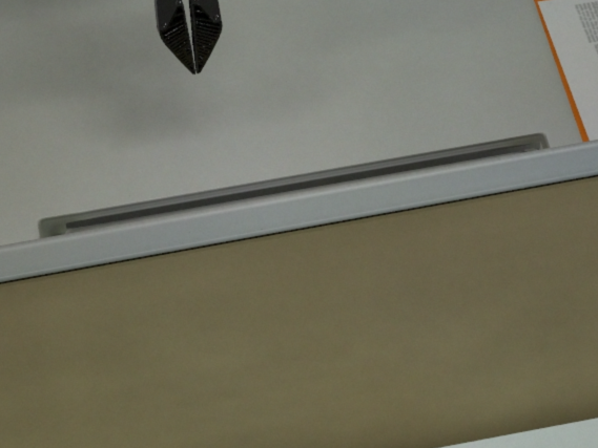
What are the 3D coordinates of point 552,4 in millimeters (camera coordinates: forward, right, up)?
(2458, 259, 224)

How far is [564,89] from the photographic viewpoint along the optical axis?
94.32 inches

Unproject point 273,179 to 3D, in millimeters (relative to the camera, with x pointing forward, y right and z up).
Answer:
(2331, -24, 43)

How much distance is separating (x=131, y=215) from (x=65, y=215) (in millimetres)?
63

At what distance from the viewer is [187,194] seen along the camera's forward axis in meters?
2.321

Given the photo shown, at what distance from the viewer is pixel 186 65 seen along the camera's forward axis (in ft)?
7.327

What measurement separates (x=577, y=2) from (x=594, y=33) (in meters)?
0.044

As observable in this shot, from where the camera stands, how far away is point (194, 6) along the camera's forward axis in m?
2.218

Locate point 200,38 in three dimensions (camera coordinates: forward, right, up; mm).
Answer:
(2223, -91, 171)

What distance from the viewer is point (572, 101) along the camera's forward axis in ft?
7.828

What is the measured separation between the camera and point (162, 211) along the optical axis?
7.610ft

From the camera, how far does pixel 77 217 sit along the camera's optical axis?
230.6 centimetres

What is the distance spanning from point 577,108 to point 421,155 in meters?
0.165

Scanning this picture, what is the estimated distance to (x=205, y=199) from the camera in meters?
2.319

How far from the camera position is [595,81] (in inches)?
94.34
